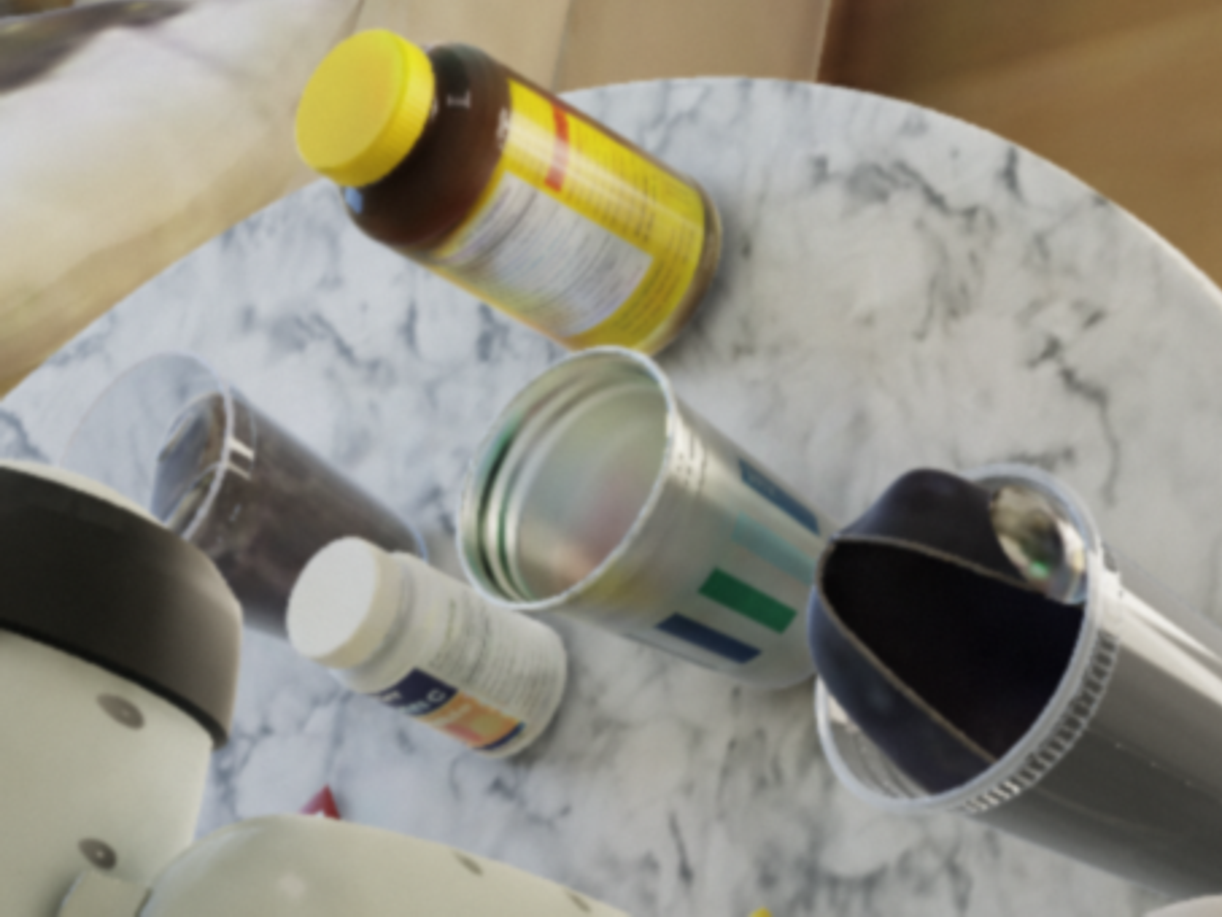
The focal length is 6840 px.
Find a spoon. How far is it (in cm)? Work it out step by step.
Location: (1034, 524)
Edge pixels: (1010, 485), (1079, 601)
Span in the image = √((1079 - 1010)² + (601 - 485)²) = 135 px
Physical span ≈ 4.1 cm
Distance = focal length · physical span / span in the image = 6840 · 4.1 / 135 = 207.7 cm
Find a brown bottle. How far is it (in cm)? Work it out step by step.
Location: (492, 203)
Edge pixels: (485, 302), (593, 118)
Span in the image = √((593 - 485)² + (302 - 118)²) = 213 px
Physical span ≈ 7.6 cm
Distance = focal length · physical span / span in the image = 6840 · 7.6 / 213 = 244.1 cm
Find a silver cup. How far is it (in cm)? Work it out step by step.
Location: (667, 546)
Edge pixels: (619, 636), (691, 407)
Span in the image = √((691 - 619)² + (636 - 407)²) = 240 px
Physical span ≈ 8.2 cm
Distance = focal length · physical span / span in the image = 6840 · 8.2 / 240 = 233.7 cm
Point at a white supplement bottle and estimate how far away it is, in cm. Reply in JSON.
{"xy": [419, 667], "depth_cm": 237.9}
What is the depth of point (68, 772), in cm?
151.1
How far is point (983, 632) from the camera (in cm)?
216.7
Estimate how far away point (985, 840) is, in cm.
225.7
